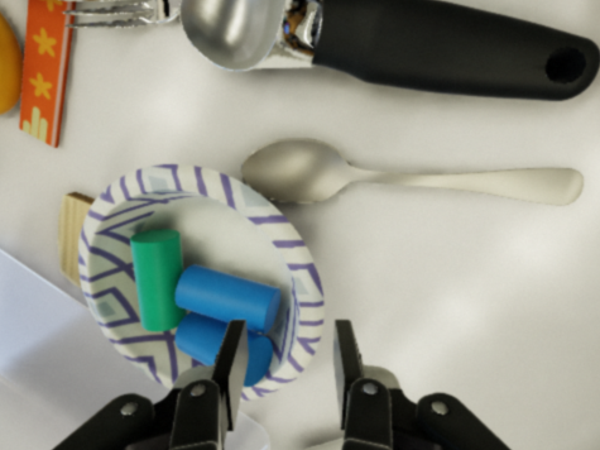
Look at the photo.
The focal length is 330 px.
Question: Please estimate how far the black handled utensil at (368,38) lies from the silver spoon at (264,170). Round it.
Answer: Roughly 3 in.

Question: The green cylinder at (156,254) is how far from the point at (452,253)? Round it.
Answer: It's about 7 in.

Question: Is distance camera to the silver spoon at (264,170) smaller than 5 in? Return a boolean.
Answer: false

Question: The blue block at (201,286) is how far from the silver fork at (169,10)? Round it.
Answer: Around 6 in, point to point.

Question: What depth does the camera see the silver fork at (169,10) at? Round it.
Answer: Its depth is about 7 in.

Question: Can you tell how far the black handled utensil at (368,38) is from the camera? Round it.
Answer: Around 5 in.

